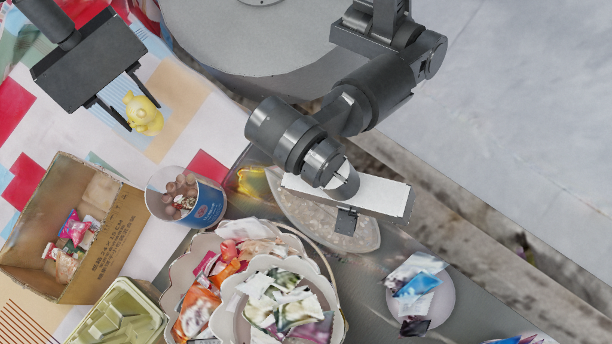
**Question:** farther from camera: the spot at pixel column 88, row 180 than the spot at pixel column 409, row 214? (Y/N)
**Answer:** Y

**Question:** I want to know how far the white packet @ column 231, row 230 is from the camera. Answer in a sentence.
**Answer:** The camera is separated from the white packet @ column 231, row 230 by 1.26 meters.

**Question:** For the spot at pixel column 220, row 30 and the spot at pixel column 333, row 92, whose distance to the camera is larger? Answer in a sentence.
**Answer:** Between the spot at pixel column 220, row 30 and the spot at pixel column 333, row 92, the greater distance from the camera belongs to the spot at pixel column 220, row 30.

